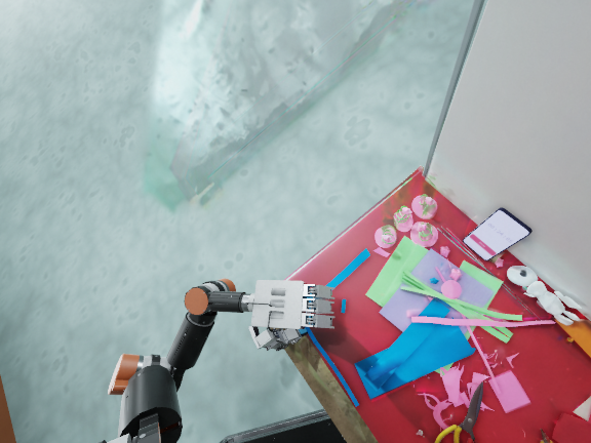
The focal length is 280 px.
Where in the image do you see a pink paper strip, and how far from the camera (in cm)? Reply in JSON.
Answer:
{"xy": [459, 322], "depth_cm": 61.9}

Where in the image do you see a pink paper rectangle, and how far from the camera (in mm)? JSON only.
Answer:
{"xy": [513, 402], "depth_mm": 560}

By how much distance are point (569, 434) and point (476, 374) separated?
18.1cm

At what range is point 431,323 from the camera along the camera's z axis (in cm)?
64.1

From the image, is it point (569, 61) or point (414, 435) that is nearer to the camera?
point (569, 61)

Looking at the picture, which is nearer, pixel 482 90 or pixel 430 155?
pixel 482 90

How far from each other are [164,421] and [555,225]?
2.617ft

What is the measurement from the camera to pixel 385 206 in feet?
2.480

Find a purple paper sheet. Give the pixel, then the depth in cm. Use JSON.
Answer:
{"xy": [428, 269], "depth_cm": 67.7}

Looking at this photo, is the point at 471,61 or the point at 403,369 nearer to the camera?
the point at 471,61

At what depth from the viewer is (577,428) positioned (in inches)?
20.29

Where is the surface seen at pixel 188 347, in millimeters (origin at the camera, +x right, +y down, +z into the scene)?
(-264, 316, 718)

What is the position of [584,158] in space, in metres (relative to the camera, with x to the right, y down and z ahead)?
(0.370, -0.080, 0.330)

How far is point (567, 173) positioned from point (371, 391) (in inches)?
23.06

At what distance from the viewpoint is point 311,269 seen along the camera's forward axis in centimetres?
77.9

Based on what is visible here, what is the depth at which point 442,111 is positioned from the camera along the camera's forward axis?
500 mm

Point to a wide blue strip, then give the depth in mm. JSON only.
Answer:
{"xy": [390, 363], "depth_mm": 649}

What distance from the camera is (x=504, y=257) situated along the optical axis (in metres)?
0.633

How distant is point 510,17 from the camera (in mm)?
295

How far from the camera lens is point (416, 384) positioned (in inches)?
24.76

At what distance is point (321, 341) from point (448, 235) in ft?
1.404
